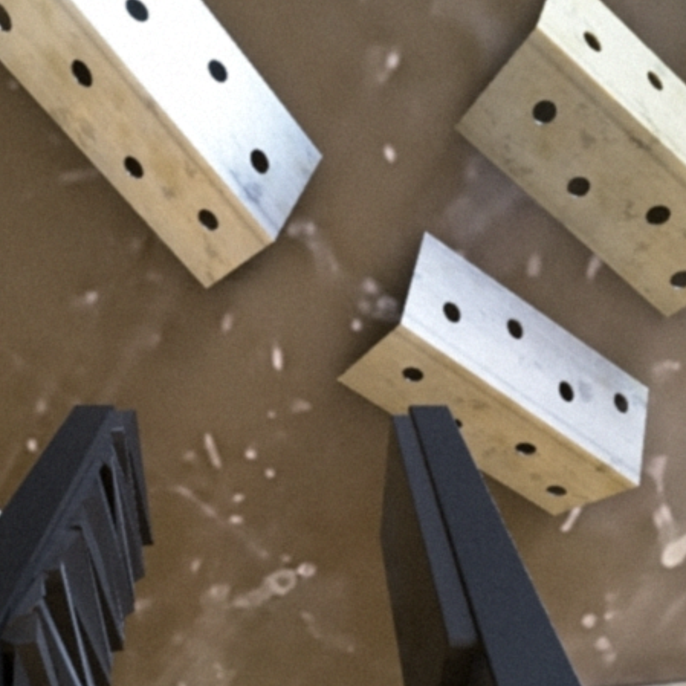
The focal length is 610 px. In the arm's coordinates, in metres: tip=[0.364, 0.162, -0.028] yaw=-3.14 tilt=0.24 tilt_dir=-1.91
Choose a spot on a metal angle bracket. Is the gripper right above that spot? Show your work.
Metal angle bracket: pixel (587, 431)
Where the gripper would land: (256, 381)
Offset right in the image ≈ 0.089 m
Offset up in the image ≈ -0.011 m
Image right, in the arm's axes = (cos(yaw), sin(yaw)) = (cos(-3.14), sin(-3.14)) = (-1.000, -0.002)
Image up, in the arm's axes = (-sin(yaw), cos(yaw)) = (0.002, -1.000)
Move = offset right * image right + offset up * image up = 0.089 * (-1.000, -0.002) + (-0.011) * (0.002, -1.000) = (-0.089, 0.011) m
Target = tip + move = (0.364, 0.162) + (-0.089, 0.011) = (0.275, 0.173) m
Distance to move = sqrt((-0.089)^2 + 0.011^2) = 0.090 m
Lined up (within 0.02 m)? 0.090 >= 0.02, so no
